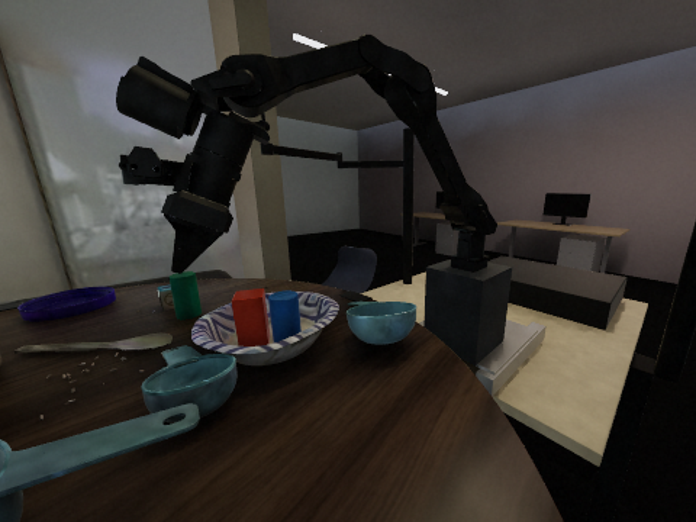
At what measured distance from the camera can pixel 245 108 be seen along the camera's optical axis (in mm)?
371

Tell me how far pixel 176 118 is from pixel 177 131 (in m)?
0.017

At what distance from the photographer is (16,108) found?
1412 millimetres

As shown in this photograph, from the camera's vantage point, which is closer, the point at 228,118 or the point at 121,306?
the point at 228,118

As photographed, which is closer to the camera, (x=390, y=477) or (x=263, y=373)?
(x=390, y=477)

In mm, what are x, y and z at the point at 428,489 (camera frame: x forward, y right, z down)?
(157, 50, 135)

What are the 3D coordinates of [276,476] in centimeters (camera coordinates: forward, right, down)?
(17.9, -4.1, 13.3)

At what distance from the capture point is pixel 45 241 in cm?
155.7

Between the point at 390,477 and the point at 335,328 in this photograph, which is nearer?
the point at 390,477

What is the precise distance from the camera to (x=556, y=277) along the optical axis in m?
0.908

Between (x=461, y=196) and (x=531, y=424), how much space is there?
45.6cm

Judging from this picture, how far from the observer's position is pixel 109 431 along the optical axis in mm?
163

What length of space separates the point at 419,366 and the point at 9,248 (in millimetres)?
2005

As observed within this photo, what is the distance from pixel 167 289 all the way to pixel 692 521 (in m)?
1.922

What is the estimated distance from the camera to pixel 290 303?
0.967 ft

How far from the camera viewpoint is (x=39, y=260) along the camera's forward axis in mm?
1560

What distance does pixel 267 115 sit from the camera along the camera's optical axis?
1.955 metres
